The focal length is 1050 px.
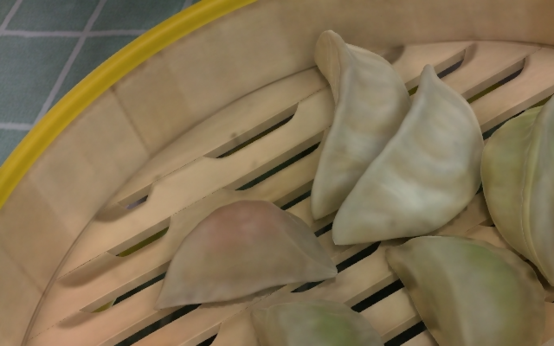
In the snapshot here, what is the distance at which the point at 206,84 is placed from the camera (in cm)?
31.1

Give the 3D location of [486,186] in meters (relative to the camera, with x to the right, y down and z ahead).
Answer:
(0.052, 0.003, 0.260)

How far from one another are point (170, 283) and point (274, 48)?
8.0 centimetres

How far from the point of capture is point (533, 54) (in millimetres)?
302

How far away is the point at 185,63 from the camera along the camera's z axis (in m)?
0.303

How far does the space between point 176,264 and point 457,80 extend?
9.8cm

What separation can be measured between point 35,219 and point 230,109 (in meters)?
0.070

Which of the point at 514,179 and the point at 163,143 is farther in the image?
the point at 163,143

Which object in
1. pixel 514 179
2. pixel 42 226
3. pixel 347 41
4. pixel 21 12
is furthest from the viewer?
pixel 21 12

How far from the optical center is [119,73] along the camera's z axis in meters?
0.288

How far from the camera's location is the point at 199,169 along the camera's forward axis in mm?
308

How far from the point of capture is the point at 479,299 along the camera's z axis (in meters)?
0.236

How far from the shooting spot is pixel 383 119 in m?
0.276

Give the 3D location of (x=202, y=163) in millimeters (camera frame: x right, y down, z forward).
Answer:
(-22, -3, 309)

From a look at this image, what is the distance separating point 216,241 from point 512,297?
3.02 inches

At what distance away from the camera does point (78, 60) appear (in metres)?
0.396

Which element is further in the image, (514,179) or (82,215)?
(82,215)
